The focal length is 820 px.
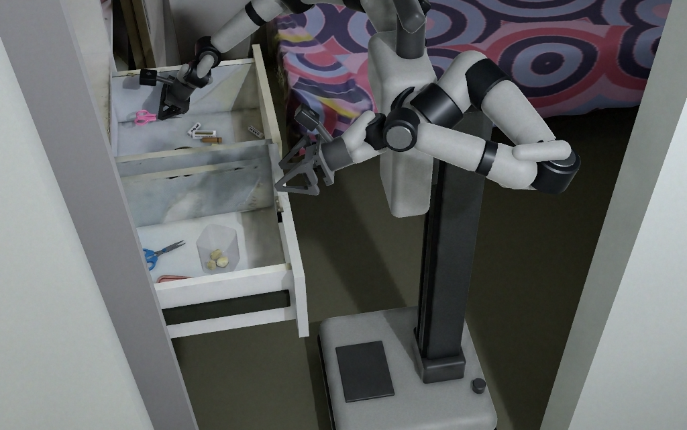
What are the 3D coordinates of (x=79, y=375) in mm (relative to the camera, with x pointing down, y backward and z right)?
(303, -1542, -497)

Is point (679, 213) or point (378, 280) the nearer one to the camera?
point (679, 213)

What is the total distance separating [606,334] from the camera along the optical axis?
1.822 metres

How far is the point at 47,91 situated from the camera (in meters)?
1.173

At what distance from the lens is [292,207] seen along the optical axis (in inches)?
128.44

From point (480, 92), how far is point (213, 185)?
705 millimetres

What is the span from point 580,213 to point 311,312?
1145mm

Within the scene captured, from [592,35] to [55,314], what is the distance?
250.8 cm

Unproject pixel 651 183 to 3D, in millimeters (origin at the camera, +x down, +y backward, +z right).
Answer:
(-57, -1502, 566)

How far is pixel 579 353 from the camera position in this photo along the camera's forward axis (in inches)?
77.31

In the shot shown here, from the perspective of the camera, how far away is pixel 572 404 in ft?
6.754

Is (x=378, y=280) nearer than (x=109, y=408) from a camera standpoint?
No

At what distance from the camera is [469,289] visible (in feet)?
9.708

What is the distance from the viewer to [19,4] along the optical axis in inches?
42.09

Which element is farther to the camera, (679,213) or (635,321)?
(635,321)

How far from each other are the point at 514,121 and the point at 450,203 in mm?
459

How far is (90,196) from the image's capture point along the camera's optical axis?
1330 mm
